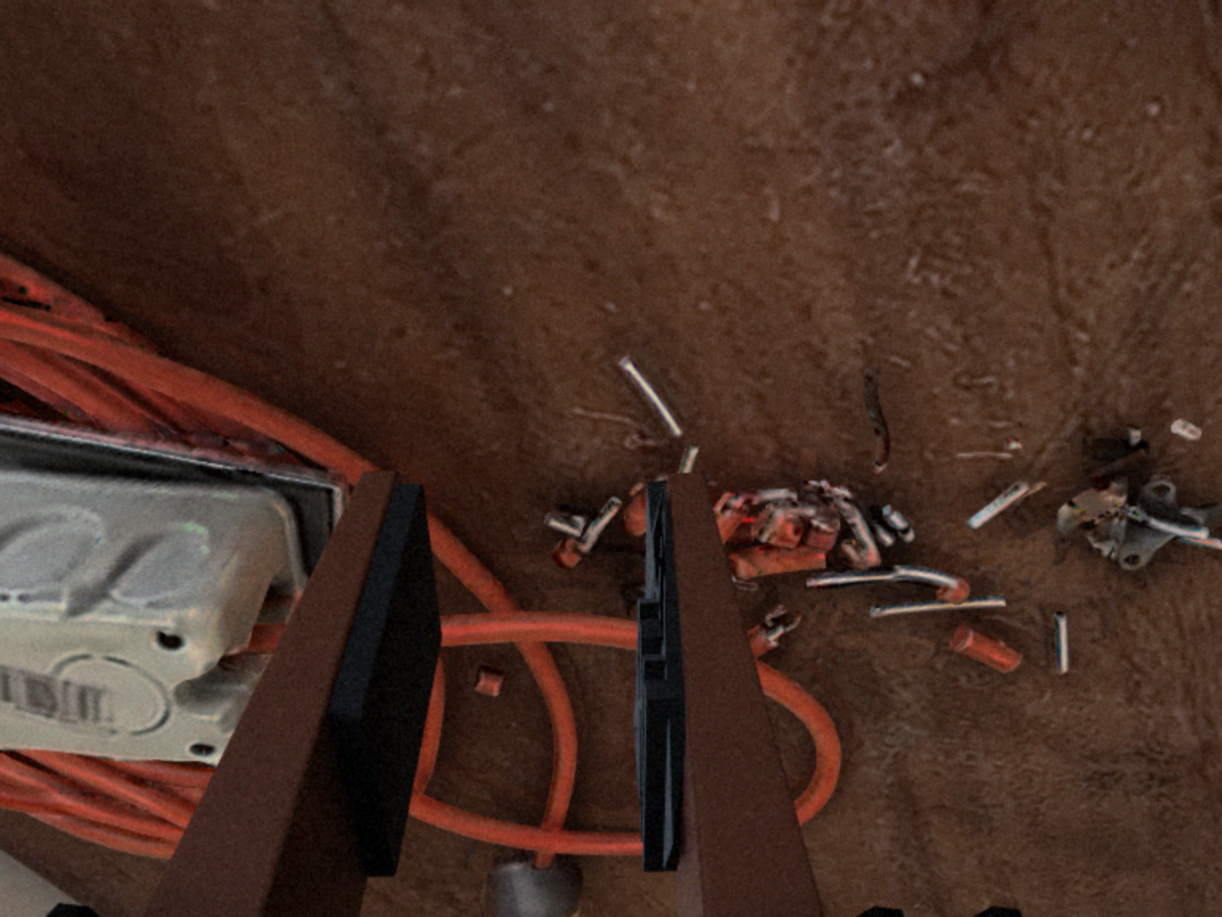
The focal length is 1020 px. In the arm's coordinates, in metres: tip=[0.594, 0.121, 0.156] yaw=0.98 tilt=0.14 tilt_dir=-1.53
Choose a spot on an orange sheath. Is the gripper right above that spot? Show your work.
Orange sheath: at (998, 658)
Where the gripper would land: (630, 176)
Offset right in the picture ≈ 0.107 m
Offset up in the picture ≈ -0.135 m
Picture right, in the arm's axes = (cos(yaw), sin(yaw)) = (cos(0.98), sin(0.98)) = (0.557, 0.830)
Picture up, in the arm's axes = (-sin(yaw), cos(yaw)) = (-0.830, 0.557)
Move = offset right × picture right + offset up × picture up = 0.107 × (0.557, 0.830) + (-0.135) × (-0.830, 0.557) = (0.172, 0.014) m
New position = tip + move = (0.594, 0.121) + (0.172, 0.014) = (0.766, 0.135) m
Distance to move = √(0.172² + 0.014²) = 0.173 m
Lined up (within 0.02 m)? 0.173 ≥ 0.02, so no
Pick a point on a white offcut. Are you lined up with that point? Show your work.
White offcut: at (653, 397)
Where the gripper would land: (630, 176)
Offset right in the picture ≈ 0.007 m
Offset up in the picture ≈ -0.055 m
Picture right, in the arm's axes = (cos(yaw), sin(yaw)) = (cos(0.98), sin(0.98)) = (0.557, 0.830)
Picture up, in the arm's axes = (-sin(yaw), cos(yaw)) = (-0.830, 0.557)
Move = offset right × picture right + offset up × picture up = 0.007 × (0.557, 0.830) + (-0.055) × (-0.830, 0.557) = (0.050, -0.025) m
New position = tip + move = (0.594, 0.121) + (0.050, -0.025) = (0.644, 0.096) m
Distance to move = √(0.050² + (-0.025)²) = 0.056 m
Lined up (within 0.02 m)? 0.056 ≥ 0.02, so no
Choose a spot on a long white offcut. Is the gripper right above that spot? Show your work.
Long white offcut: at (992, 600)
Where the gripper would land: (630, 176)
Offset right in the picture ≈ 0.102 m
Offset up in the picture ≈ -0.117 m
Picture right, in the arm's axes = (cos(yaw), sin(yaw)) = (cos(0.98), sin(0.98)) = (0.557, 0.830)
Picture up, in the arm's axes = (-sin(yaw), cos(yaw)) = (-0.830, 0.557)
Move = offset right × picture right + offset up × picture up = 0.102 × (0.557, 0.830) + (-0.117) × (-0.830, 0.557) = (0.154, 0.019) m
New position = tip + move = (0.594, 0.121) + (0.154, 0.019) = (0.748, 0.140) m
Distance to move = √(0.154² + 0.019²) = 0.155 m
Lined up (within 0.02 m)? 0.155 ≥ 0.02, so no
